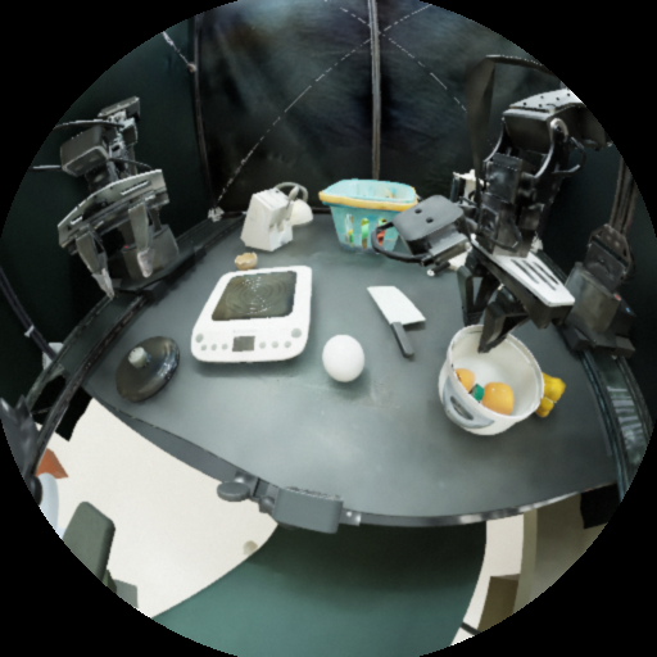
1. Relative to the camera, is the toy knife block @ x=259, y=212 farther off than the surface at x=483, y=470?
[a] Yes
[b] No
a
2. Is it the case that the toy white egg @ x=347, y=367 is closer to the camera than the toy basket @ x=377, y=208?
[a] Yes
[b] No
a
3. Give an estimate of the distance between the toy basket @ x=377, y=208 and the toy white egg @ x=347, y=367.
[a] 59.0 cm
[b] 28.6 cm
b
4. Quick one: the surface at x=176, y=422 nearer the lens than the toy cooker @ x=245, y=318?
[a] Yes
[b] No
a
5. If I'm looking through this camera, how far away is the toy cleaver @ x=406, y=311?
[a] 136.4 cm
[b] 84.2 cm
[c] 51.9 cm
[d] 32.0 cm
d
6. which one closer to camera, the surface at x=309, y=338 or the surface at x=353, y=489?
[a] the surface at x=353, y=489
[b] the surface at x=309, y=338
a
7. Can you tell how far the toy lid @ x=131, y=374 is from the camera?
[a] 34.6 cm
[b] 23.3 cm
b
